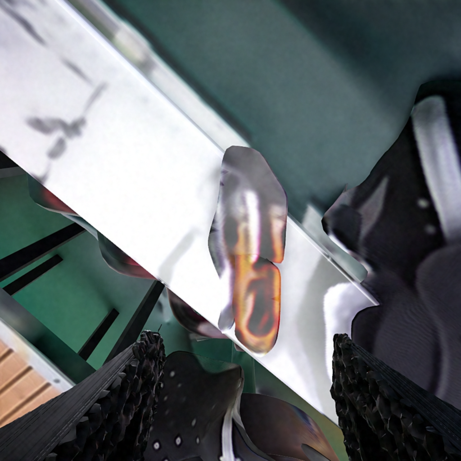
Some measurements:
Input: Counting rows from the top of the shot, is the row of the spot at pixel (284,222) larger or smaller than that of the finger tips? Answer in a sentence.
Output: The row number is smaller for the spot at pixel (284,222).
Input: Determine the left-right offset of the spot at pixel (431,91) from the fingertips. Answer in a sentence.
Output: To be in line with the spot at pixel (431,91), the fingertips should slide 90 mm right.
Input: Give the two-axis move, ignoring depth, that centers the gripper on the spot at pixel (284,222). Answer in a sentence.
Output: Aiming the tool tip at the spot at pixel (284,222) without moving forward requires 18 mm right and 24 mm up.
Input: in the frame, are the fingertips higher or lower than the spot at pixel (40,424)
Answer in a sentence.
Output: The fingertips are higher in the frame.
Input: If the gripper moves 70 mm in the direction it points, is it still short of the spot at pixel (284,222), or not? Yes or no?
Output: No
